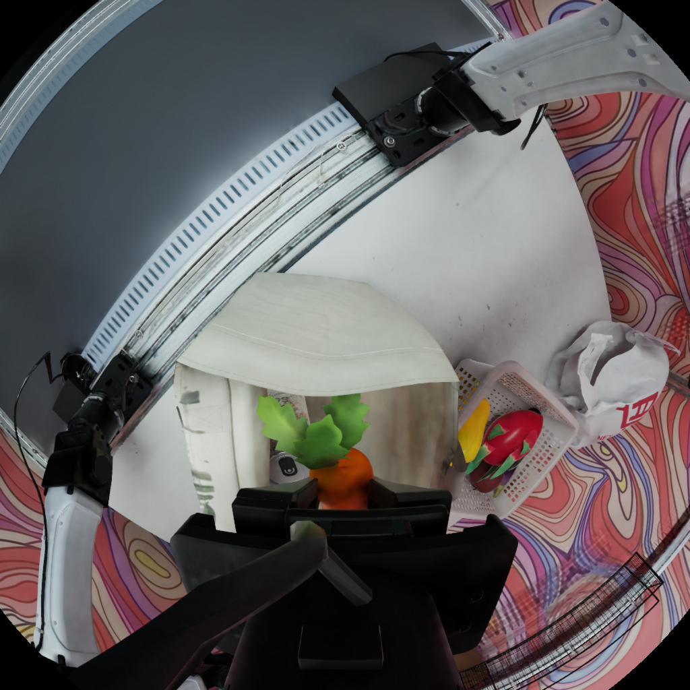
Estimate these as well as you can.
(1) Which of these two is further from the camera: the white plastic bag at (623, 364), the carrot at (324, 452)?
Solution: the white plastic bag
(2) Which of these two is further from the camera: the plastic basket at (521, 387), the spot at (67, 299)?
Solution: the plastic basket at (521, 387)
(3) Which of these two is further from the camera: the red dragon fruit at (517, 438), the spot at (505, 186)?
Solution: the red dragon fruit at (517, 438)
(4) Which of these two is further from the camera: the spot at (257, 443), the spot at (280, 184)?
Solution: the spot at (280, 184)
(5) Which of these two is further from the camera: the spot at (172, 203), the spot at (392, 318)?
Solution: the spot at (172, 203)
(6) Along the viewing direction, how far away is the spot at (233, 244), in mm?
Solution: 325 mm
(7) how far apart the carrot at (324, 452) and the plastic basket at (521, 387)
(in mm)
Solution: 400 mm
(8) Estimate, in the real 3D scene, the distance from the white plastic bag at (623, 364) to the red dragon fruit at (517, 438). (in mm)
Solution: 304 mm
